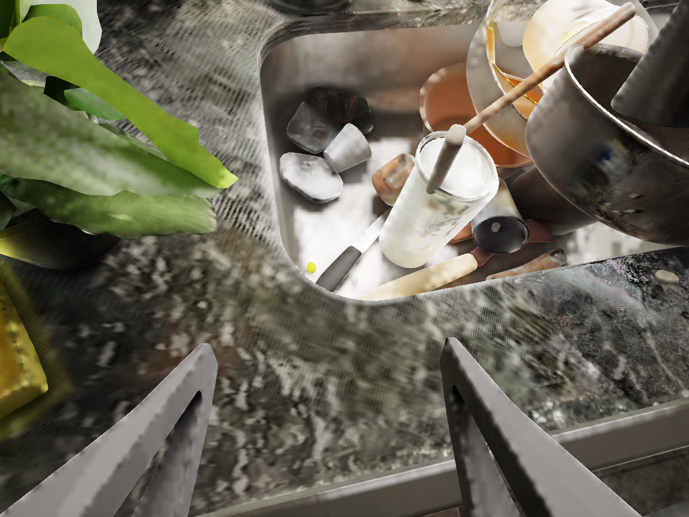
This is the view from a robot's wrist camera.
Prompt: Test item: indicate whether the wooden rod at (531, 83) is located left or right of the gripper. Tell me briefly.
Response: It's right for the wooden rod at (531, 83).

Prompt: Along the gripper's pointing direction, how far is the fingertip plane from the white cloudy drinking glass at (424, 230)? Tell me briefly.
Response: 17.5 cm in the pointing direction.

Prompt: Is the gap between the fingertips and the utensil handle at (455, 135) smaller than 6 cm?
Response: No.

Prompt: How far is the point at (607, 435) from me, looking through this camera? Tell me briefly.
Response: I'd estimate 19.6 cm.

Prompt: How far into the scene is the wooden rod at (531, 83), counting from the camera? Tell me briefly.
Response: The wooden rod at (531, 83) sits about 32.8 cm away.

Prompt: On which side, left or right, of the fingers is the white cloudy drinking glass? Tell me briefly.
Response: Should be right.

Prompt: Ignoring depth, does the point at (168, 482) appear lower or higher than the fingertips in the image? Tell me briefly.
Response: The point at (168, 482) is lower in the image.

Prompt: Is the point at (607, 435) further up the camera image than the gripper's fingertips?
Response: No.

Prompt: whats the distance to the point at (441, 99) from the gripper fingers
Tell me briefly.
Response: Approximately 43.0 cm.

